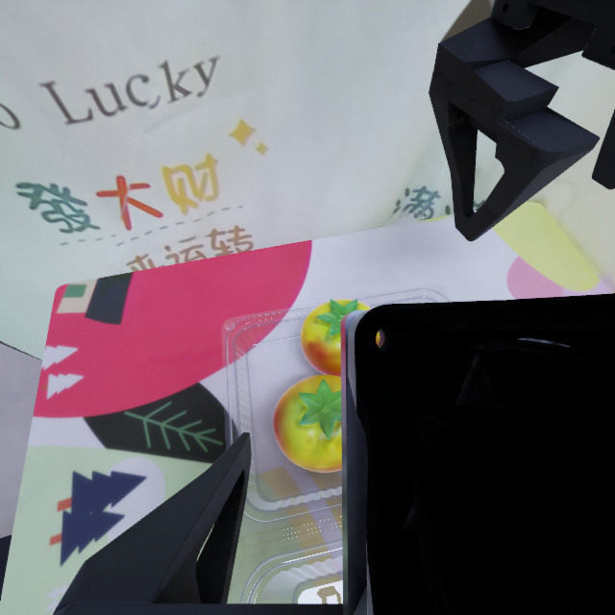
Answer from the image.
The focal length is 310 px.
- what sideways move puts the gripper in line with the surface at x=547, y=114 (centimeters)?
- Roughly 6.8 cm right.
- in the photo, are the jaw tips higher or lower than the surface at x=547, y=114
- In the photo, the jaw tips appear lower than the surface at x=547, y=114.
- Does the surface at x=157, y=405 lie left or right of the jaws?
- From what I can see, left.
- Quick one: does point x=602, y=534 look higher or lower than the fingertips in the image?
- Point x=602, y=534 is lower in the image.
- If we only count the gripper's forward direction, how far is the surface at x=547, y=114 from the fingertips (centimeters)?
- 1.5 cm forward.
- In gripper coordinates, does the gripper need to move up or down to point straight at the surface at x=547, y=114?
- In the gripper's frame, pointing straight at the surface at x=547, y=114 requires the gripper to move up.
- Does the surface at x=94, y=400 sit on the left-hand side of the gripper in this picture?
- Yep
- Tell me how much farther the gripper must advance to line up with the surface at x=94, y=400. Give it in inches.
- About 5.0 in.
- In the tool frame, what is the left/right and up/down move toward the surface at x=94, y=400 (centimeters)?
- In the gripper's own frame, pointing the fingers straight at the surface at x=94, y=400 calls for a shift of 21.1 cm left and 7.2 cm down.
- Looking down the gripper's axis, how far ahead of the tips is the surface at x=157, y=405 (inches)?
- The surface at x=157, y=405: 4.8 in.
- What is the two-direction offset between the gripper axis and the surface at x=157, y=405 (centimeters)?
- The gripper should go 15.2 cm left and 7.6 cm down.
